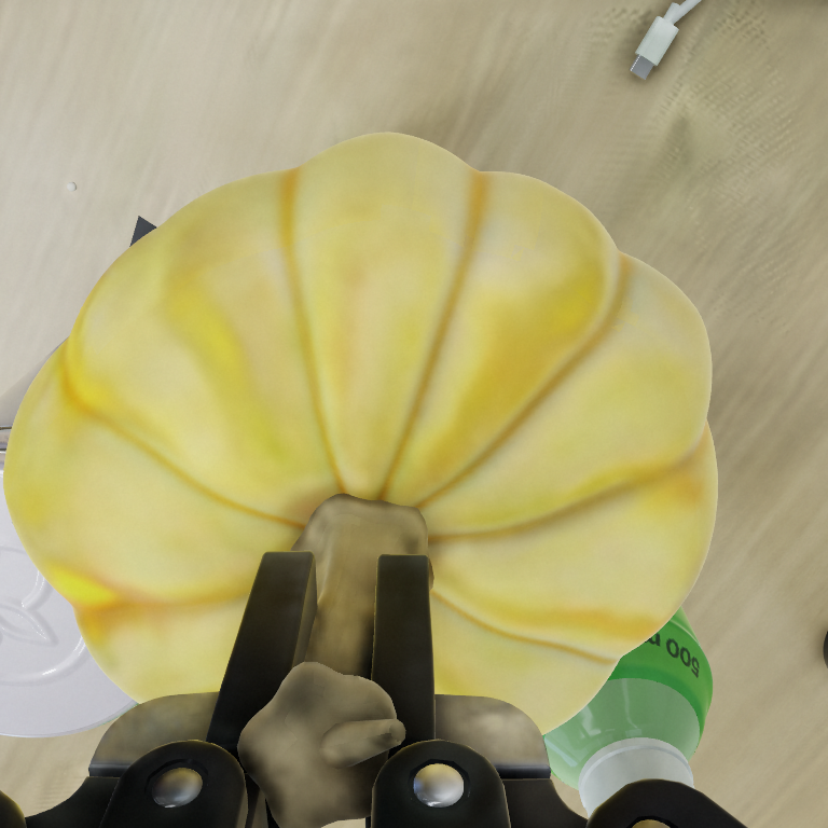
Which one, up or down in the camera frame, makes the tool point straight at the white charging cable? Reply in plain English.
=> From the wrist cam's viewpoint, getting the tool on the white charging cable means going up.
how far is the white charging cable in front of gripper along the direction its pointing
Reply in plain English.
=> The fingertips would draw level with the white charging cable after a forward move of 25.9 cm.
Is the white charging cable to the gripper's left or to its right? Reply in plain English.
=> To center on the white charging cable, the arm must translate right.
